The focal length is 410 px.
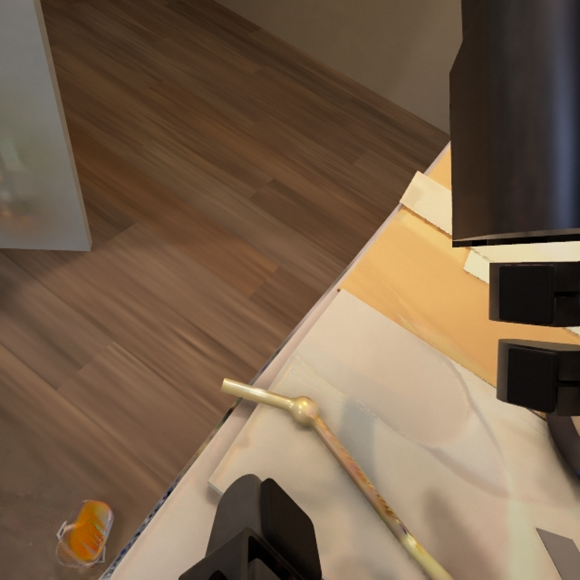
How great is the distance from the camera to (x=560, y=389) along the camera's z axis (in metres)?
0.140

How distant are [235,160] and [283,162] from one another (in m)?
0.211

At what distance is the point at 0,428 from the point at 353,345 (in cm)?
105.7

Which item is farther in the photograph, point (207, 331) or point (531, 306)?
point (207, 331)

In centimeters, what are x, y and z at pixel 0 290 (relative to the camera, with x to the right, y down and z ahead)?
(-80.9, 0.1, 115.2)

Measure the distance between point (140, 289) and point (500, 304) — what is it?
1.228 meters

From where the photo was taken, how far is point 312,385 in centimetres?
21.2

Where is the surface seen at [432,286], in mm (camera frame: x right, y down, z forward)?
(97, -2, 280)

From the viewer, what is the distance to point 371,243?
0.295 metres

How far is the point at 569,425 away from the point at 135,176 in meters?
1.577

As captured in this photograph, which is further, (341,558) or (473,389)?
(473,389)

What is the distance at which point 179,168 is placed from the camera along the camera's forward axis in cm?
161.3

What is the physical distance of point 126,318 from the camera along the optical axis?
1193 millimetres

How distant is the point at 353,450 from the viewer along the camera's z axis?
0.198 meters

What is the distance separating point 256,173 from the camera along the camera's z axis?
1.703m

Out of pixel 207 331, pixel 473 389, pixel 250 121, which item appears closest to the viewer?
pixel 473 389

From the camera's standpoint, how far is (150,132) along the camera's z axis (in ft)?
5.559

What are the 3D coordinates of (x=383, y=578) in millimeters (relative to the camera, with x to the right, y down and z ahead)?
(39, 119, 170)

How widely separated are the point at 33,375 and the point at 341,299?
1066 mm

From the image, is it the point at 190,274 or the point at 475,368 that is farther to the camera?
the point at 190,274

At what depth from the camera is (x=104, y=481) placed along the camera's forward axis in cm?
94.7

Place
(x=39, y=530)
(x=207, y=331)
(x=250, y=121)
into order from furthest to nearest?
(x=250, y=121), (x=207, y=331), (x=39, y=530)

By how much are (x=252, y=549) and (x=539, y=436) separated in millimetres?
200
